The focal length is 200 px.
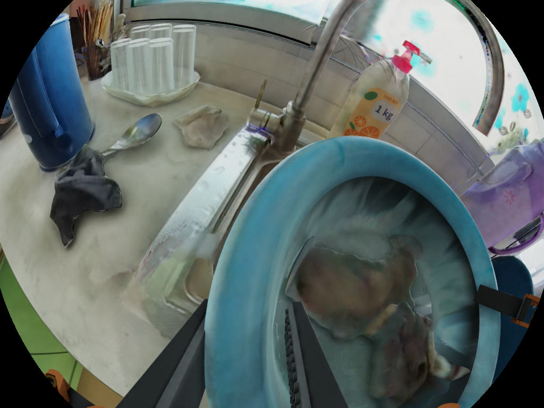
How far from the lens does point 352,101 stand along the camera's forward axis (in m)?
0.291

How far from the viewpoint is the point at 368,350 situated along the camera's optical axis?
0.446 feet

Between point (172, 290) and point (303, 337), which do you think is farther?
point (172, 290)

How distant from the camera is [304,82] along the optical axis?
23.8cm

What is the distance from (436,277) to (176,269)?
33.1 centimetres

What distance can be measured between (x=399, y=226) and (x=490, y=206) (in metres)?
0.269

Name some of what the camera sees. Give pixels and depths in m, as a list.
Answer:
- tall blue jug [73,129]: 0.186 m
- clear glass [161,55]: 0.255 m
- dish soap bottle [388,82]: 0.234 m
- black cloth [89,178]: 0.174 m

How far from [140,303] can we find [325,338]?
7.42 inches

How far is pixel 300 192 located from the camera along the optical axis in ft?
0.342

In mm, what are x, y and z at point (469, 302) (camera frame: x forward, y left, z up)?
(132, -247, -123)

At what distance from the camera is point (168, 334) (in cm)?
15.1

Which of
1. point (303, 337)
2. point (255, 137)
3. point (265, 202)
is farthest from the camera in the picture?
point (255, 137)

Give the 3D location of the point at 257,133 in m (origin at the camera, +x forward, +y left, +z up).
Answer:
(0.348, 0.026, 0.131)

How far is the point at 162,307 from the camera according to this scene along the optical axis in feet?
0.538

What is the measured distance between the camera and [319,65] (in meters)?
0.211

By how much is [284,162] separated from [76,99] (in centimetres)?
36.6

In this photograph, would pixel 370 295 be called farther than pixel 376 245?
No

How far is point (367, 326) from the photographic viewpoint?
0.145 metres
